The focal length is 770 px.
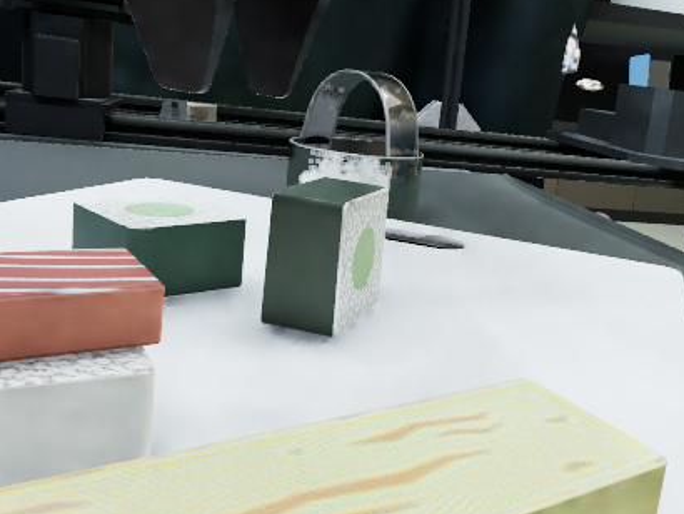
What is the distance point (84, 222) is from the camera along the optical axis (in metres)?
0.242

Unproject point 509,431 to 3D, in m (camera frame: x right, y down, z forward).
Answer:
(0.021, 0.021, 0.093)

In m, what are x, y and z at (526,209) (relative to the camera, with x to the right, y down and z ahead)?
(0.121, -0.031, 0.481)

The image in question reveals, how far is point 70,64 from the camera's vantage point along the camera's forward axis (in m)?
0.554

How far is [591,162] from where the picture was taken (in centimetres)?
65.6

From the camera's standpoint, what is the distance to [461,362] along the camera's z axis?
203mm

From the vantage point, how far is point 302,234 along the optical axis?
0.683ft

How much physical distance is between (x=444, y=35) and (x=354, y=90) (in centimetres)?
11.5

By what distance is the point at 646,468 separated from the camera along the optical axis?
0.282ft

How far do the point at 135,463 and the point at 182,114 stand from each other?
0.582 m

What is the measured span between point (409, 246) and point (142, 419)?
205 millimetres

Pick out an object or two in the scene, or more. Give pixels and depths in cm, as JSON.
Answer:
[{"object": "round steel biscuit cutter", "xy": [342, 159], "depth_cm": 38.7}, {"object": "red striped sushi topping", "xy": [42, 316], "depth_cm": 13.0}]

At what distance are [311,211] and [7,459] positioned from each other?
99 millimetres

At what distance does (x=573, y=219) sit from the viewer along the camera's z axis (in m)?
0.463

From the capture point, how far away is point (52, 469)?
0.427 feet
